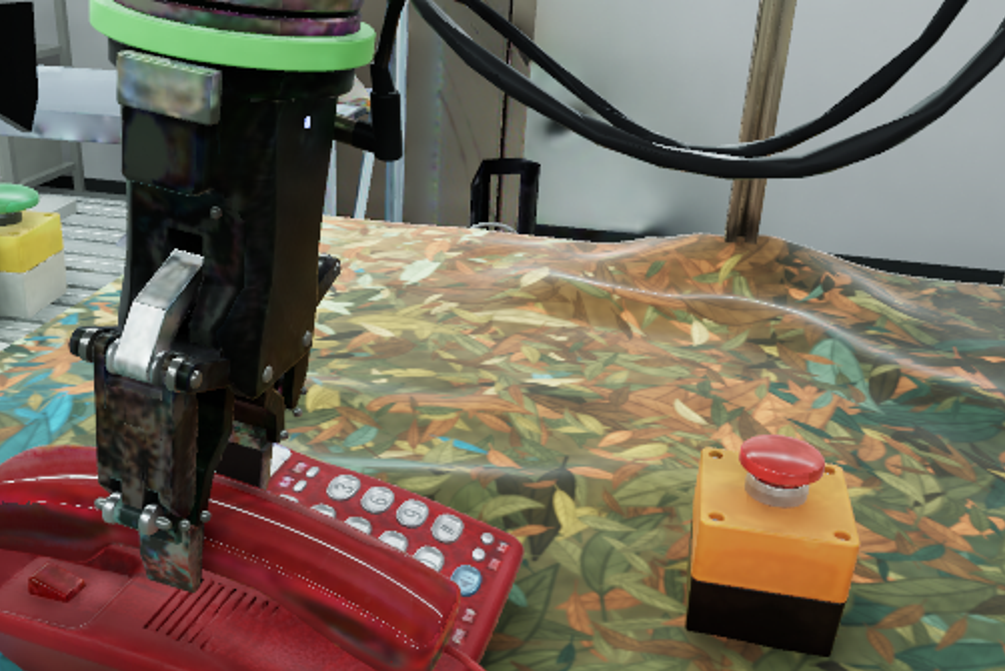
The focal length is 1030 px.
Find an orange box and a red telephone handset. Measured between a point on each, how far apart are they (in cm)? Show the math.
Orange box: pixel (755, 535), depth: about 46.7 cm
Red telephone handset: pixel (341, 601), depth: about 37.1 cm
Gap across the image: about 17.5 cm
Depth gap = 46.7 - 37.1 = 9.6 cm
Straight-line distance = sqrt(gap across the image^2 + depth gap^2) = sqrt(17.5^2 + 9.6^2) = 20.0 cm
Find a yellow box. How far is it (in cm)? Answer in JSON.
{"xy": [31, 265], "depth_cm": 80.8}
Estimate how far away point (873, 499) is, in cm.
62.3
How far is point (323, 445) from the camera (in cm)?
65.0
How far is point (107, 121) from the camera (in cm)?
177.3
